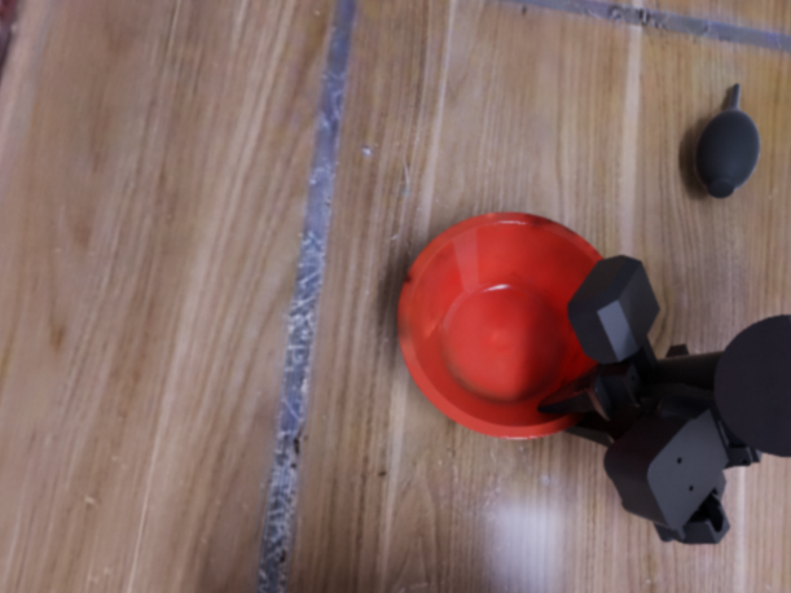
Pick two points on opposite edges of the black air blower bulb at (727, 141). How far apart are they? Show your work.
Real size: about 5.4 cm
Edges: (705, 126), (757, 162)
Size in pixels = sqrt((757 - 705)^2 + (162 - 126)^2) = 63 px
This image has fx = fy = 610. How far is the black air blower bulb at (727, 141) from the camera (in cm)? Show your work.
Distance = focal length * real size / size in pixels = 610 * 5.4 / 63 = 52.3 cm
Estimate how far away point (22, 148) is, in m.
0.469
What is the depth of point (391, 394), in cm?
47.2
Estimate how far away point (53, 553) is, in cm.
42.0
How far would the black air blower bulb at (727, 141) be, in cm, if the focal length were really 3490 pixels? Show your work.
Distance = focal length * real size / size in pixels = 3490 * 5.4 / 63 = 299.1 cm
